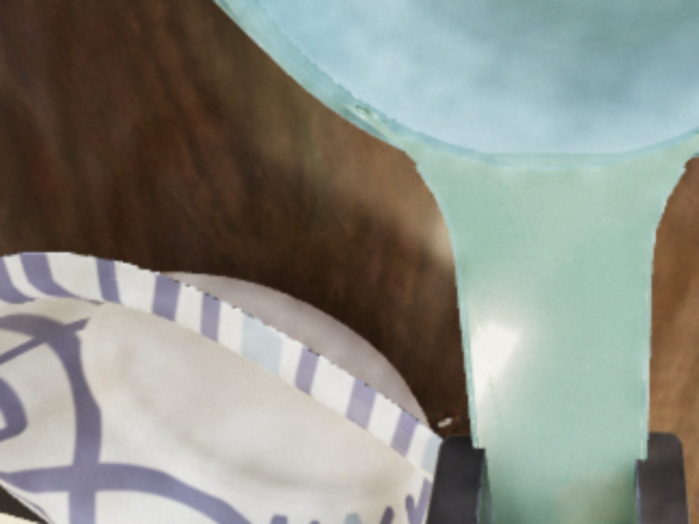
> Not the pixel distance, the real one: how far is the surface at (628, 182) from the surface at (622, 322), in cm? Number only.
1.7
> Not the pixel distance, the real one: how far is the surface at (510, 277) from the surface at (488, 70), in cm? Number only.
3.2
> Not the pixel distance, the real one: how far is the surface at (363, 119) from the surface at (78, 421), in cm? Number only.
20.1
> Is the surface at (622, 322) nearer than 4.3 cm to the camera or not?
No
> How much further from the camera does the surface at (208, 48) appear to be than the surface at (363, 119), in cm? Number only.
9.0
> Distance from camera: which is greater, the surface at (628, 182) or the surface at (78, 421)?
surface at (78, 421)
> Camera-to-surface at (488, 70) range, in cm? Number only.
10.4
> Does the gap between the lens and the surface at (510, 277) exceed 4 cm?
Yes
